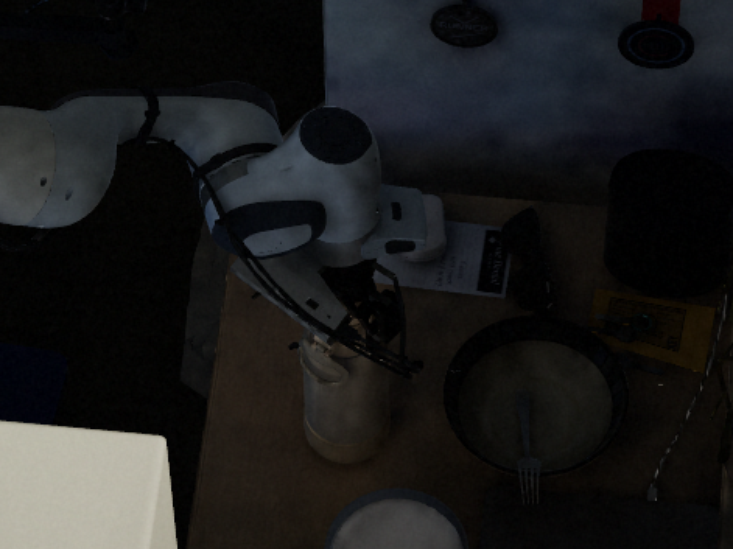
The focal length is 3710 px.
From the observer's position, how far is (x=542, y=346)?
408.6cm

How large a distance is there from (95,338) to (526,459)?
1180 millimetres

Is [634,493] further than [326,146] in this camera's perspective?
Yes

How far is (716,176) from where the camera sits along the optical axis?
4.05 metres

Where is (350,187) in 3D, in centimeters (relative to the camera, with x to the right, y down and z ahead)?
(-1.5, -8.4, 358.6)

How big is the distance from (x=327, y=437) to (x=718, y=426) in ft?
1.42

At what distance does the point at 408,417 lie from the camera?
4.07m

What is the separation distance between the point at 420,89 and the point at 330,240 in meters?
0.59

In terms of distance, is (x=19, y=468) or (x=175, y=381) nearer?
(x=19, y=468)

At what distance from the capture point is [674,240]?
404.5 cm

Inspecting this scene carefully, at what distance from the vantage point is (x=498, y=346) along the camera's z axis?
4.08 meters

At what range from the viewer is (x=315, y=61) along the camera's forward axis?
5268 mm

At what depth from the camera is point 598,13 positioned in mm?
4060

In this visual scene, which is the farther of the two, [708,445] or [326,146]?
[708,445]

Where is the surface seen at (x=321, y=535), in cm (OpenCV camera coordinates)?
(-4.9, 28.2, 399.6)

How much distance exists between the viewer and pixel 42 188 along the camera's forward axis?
3427 mm

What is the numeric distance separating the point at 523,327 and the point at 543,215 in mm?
188
